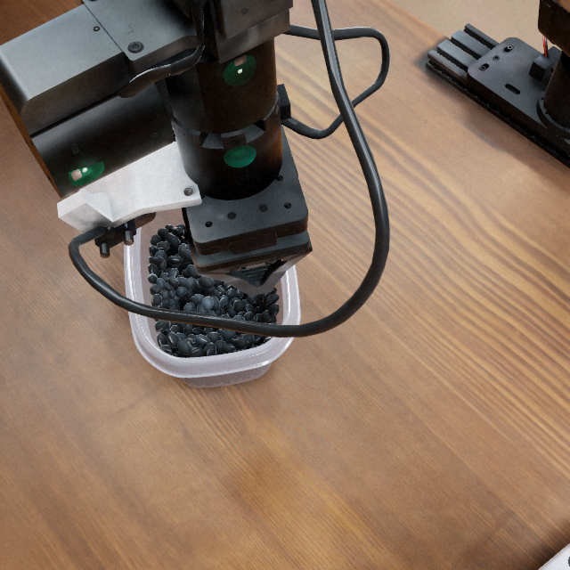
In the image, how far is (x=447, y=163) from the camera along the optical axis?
2.251 ft

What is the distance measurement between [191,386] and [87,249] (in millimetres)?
156

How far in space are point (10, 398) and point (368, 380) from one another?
0.270 m

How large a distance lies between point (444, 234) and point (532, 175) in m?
0.105

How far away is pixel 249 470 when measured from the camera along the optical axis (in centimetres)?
54.8

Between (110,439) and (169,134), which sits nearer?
(169,134)

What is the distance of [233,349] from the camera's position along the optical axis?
0.547 meters

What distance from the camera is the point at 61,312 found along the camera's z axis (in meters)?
0.613

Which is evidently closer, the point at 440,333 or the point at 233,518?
the point at 233,518

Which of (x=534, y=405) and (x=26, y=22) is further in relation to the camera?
(x=26, y=22)

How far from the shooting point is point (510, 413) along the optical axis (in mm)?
568

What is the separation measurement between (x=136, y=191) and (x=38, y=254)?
24.9 cm

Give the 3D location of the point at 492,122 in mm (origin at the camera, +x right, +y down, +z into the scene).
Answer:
(193, -150, 710)

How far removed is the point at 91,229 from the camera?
42.1 cm

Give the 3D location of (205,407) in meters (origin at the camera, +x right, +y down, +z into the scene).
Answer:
(-0.059, 0.091, 0.572)

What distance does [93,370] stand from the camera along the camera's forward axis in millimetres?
588

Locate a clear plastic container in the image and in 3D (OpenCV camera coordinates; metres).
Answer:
[260,364], at (-0.017, 0.054, 0.518)

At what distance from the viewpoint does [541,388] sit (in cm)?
57.8
